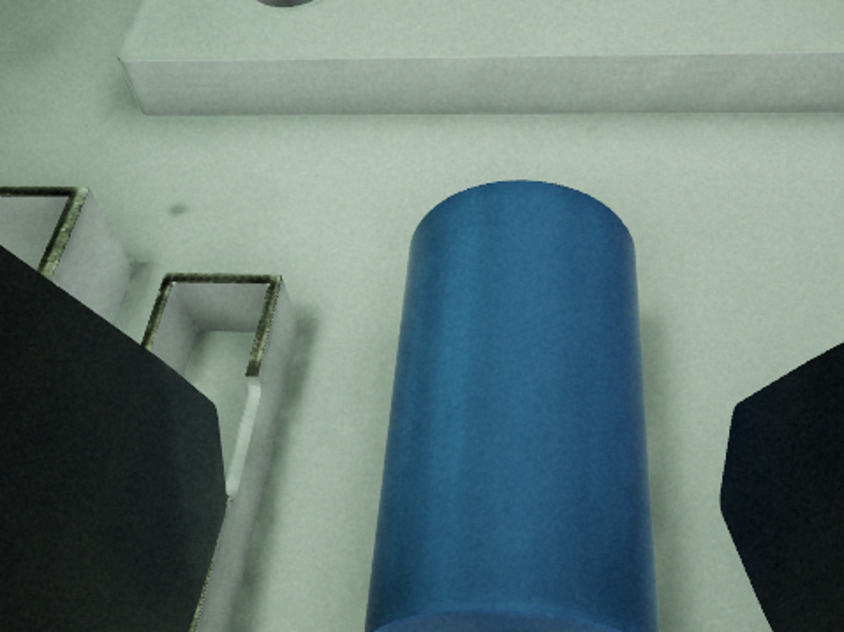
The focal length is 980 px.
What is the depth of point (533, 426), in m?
0.11
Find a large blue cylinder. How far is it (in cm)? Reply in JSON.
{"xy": [513, 365], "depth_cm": 11.2}
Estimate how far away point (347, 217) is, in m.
0.17
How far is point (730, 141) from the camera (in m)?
0.17
